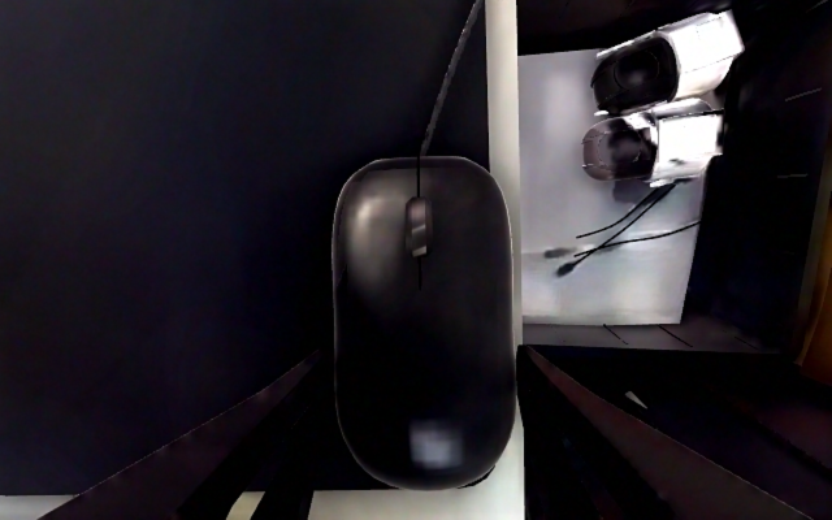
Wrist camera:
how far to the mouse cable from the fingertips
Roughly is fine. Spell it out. three inches
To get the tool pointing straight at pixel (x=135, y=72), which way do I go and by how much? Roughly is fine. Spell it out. left four inches / up four inches
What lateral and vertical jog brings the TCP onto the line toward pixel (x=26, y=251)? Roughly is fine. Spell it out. left six inches / up one inch
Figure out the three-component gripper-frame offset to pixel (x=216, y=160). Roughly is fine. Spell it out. left three inches / up two inches / forward one inch
